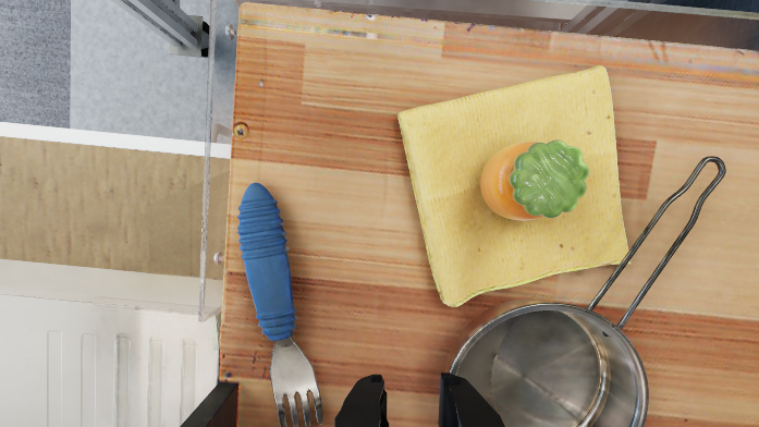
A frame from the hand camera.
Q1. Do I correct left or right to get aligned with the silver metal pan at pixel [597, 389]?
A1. right

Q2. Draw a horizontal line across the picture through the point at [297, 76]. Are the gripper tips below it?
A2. yes

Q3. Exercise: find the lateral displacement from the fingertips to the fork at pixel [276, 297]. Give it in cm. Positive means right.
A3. -6.8

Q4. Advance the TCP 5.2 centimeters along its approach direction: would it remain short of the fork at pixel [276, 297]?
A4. no

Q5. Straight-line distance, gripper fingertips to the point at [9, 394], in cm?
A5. 23.1

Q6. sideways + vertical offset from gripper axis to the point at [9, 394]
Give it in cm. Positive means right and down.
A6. [-22.5, 2.3]

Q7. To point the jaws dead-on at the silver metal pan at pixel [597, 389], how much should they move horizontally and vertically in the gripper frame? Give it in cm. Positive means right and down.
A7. [10.9, 2.0]

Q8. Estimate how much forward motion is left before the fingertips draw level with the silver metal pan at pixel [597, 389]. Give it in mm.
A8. 46

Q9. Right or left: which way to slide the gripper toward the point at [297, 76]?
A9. left

